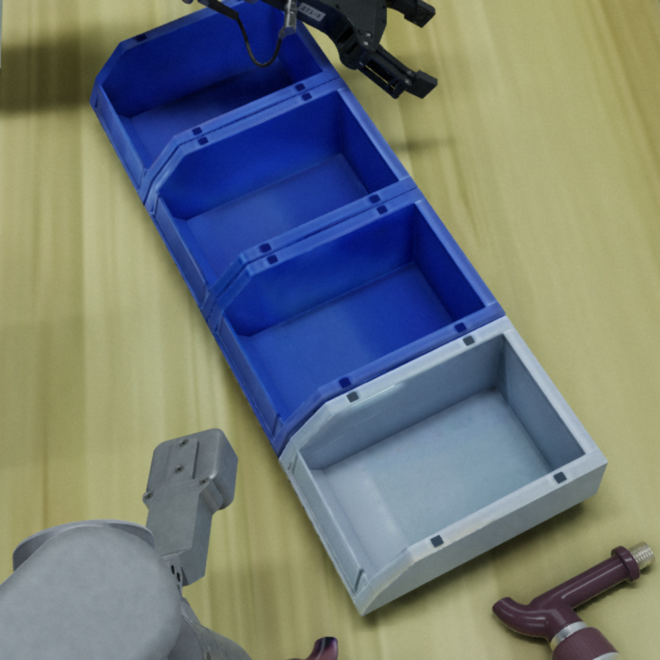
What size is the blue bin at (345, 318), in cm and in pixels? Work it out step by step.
Physical size ≈ 18.5 cm
Edges: (235, 379), (455, 239)
Size in the image = √((455 − 235)² + (379 − 239)²) = 261 px
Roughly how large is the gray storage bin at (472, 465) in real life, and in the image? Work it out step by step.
Physical size ≈ 18.5 cm
Edges: (312, 525), (562, 395)
Size in the image = √((562 − 312)² + (525 − 395)²) = 282 px
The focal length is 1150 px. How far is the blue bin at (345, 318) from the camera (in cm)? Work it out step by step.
Distance from the camera = focal length × physical size ÷ size in the image = 1150 × 18.5 ÷ 261 = 81.5 cm
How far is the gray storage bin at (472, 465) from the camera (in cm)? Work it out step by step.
Distance from the camera = focal length × physical size ÷ size in the image = 1150 × 18.5 ÷ 282 = 75.4 cm
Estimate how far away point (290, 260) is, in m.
0.817
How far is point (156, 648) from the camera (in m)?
0.416
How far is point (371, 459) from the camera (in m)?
0.816
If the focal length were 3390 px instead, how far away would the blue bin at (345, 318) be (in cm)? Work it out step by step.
Distance from the camera = focal length × physical size ÷ size in the image = 3390 × 18.5 ÷ 261 = 240.3 cm
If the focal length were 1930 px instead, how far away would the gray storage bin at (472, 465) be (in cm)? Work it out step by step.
Distance from the camera = focal length × physical size ÷ size in the image = 1930 × 18.5 ÷ 282 = 126.6 cm
